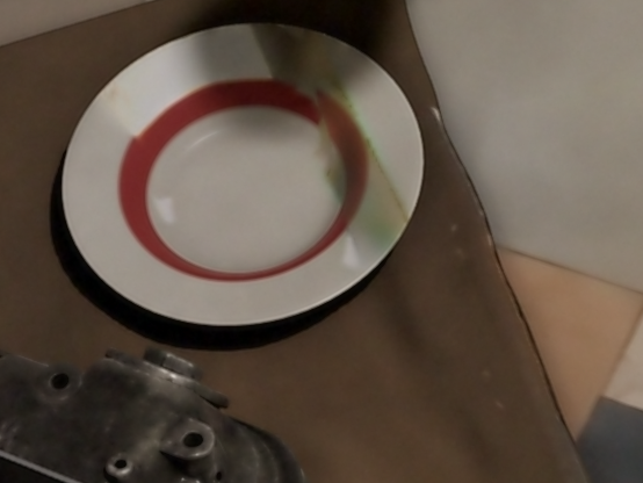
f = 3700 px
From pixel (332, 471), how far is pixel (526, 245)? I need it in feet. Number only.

0.5

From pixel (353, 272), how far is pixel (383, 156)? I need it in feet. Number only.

0.2

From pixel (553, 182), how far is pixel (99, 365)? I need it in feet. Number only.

0.9

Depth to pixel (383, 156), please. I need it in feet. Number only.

5.7

